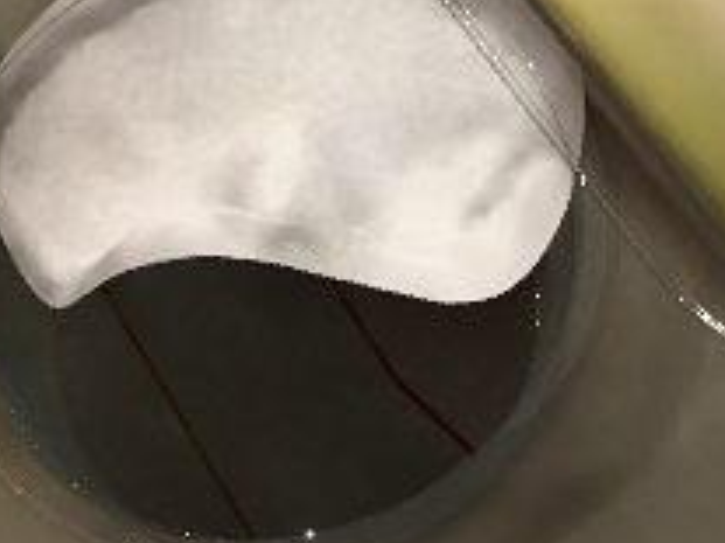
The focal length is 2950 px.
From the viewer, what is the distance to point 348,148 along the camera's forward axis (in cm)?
34.9

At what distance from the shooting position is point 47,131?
0.357m

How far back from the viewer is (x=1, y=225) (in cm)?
35.7

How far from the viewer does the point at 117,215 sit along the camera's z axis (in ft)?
1.153

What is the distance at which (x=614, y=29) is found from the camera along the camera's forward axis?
33.9 cm

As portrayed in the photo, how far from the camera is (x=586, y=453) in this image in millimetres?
365

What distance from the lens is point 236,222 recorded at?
0.350 meters

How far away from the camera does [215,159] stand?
0.352 metres
